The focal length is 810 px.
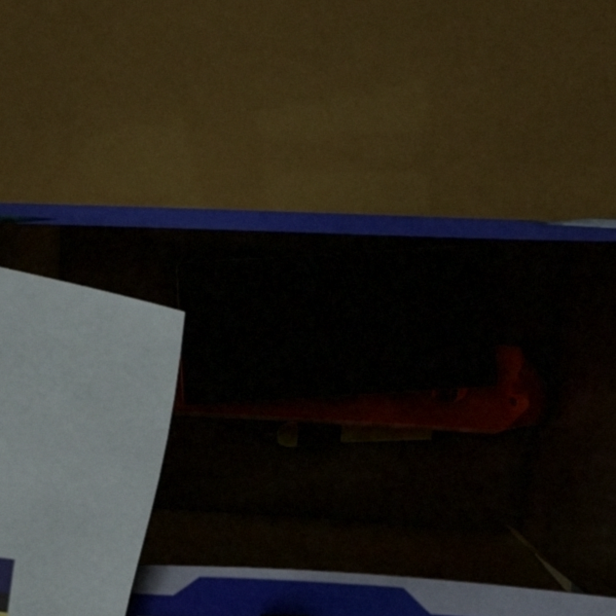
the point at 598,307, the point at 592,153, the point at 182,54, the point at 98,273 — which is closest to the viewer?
the point at 182,54

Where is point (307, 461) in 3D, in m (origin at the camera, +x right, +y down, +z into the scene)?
(-0.001, 0.078, 0.408)

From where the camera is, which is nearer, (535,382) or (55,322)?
(55,322)

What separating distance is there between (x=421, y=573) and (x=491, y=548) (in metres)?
0.049

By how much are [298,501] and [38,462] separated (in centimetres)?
26.0

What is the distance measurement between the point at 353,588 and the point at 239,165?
0.312ft

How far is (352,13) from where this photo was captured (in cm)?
13.9

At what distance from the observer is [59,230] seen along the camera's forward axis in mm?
379

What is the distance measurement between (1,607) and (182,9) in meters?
0.130

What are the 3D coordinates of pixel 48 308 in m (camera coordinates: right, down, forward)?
(-0.051, 0.000, 0.159)

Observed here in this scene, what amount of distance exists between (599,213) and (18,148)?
114mm

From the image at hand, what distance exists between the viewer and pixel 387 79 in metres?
0.147

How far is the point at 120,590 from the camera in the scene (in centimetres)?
17.4

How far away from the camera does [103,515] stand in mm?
170

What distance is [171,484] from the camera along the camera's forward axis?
1.326 ft

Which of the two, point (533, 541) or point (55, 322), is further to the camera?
point (533, 541)

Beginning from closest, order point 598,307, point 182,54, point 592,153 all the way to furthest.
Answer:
point 182,54 → point 592,153 → point 598,307

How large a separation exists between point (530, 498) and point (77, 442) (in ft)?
0.988

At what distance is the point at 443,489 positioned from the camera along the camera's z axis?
417 millimetres

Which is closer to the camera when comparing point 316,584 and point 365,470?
point 316,584

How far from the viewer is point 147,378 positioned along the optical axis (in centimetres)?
16.4

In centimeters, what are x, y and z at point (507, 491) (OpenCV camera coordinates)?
(10.2, 9.5, 41.9)

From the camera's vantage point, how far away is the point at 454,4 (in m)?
0.140
